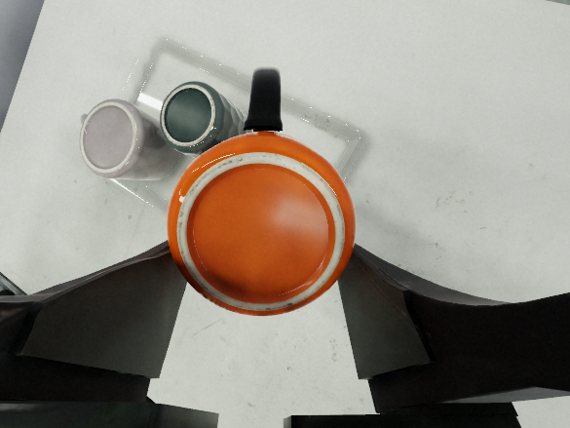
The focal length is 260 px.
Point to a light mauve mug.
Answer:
(130,134)

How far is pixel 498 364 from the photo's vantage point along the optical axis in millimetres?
54

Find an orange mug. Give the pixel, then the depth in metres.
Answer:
(256, 213), 0.107 metres

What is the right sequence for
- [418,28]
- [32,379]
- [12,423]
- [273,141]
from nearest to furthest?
[12,423], [32,379], [273,141], [418,28]

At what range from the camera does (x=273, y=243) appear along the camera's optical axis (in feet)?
0.36

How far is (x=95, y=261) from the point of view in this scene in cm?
43.8

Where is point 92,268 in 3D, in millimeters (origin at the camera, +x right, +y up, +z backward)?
(-338, -94, -440)

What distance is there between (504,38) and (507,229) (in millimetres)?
215

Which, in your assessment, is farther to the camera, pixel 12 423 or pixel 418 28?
pixel 418 28

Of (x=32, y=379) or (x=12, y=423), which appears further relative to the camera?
(x=32, y=379)

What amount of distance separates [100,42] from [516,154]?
2.106 ft

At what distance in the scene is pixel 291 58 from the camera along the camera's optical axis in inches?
13.70

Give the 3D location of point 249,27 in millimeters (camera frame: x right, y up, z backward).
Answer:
(-53, 272, -362)

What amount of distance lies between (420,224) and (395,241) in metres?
0.04

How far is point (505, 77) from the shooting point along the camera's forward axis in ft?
0.95

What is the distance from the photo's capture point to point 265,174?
0.10m

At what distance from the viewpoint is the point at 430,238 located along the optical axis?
1.029 feet

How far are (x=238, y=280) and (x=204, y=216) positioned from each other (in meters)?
0.03

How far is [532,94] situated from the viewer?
286 millimetres
